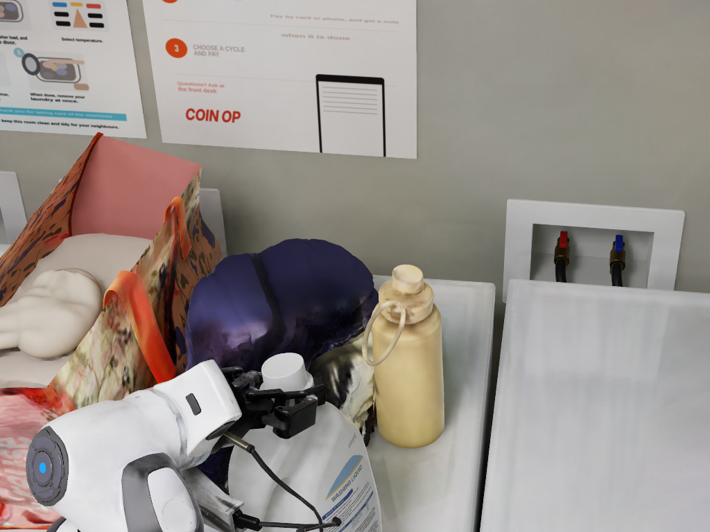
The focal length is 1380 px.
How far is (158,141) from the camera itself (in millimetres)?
2221

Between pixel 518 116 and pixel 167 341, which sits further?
pixel 518 116

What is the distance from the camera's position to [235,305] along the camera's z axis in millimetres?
1777

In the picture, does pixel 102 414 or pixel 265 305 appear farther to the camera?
pixel 265 305

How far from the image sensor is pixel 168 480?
1260 millimetres

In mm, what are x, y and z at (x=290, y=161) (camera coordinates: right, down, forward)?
(-104, -167, 2205)

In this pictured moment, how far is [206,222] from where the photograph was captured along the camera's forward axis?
230.4 cm

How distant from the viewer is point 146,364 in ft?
5.659

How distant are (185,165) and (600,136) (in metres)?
0.633

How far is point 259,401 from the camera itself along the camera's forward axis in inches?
56.08

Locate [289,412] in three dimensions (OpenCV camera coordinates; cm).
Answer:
(-6.6, 14.8, 139.4)

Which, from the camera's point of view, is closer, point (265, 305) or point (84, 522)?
point (84, 522)

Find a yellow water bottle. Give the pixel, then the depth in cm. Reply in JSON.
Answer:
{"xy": [414, 391], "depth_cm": 176.4}

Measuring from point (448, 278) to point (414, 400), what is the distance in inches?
21.82

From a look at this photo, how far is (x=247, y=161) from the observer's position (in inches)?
87.33

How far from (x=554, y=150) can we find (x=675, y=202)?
0.683ft

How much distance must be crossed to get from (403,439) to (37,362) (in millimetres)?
483

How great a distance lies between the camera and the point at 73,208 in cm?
200.8
